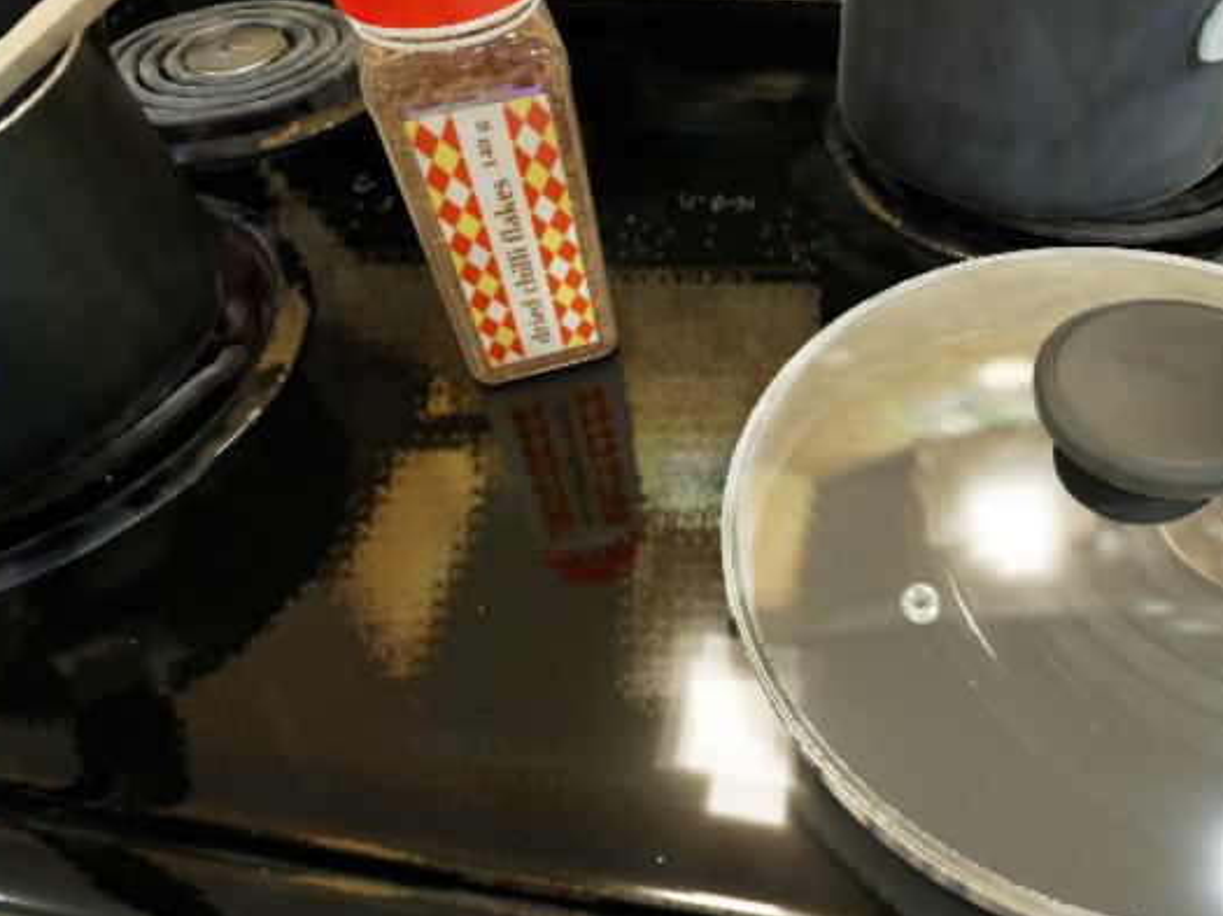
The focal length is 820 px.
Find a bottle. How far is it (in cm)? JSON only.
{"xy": [457, 85], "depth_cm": 22.1}
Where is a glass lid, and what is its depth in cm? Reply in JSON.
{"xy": [1009, 506], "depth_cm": 19.5}
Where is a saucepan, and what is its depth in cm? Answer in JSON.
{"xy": [1119, 87], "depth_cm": 28.2}
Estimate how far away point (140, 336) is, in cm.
27.4
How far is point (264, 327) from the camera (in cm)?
36.2
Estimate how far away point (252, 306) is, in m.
0.372
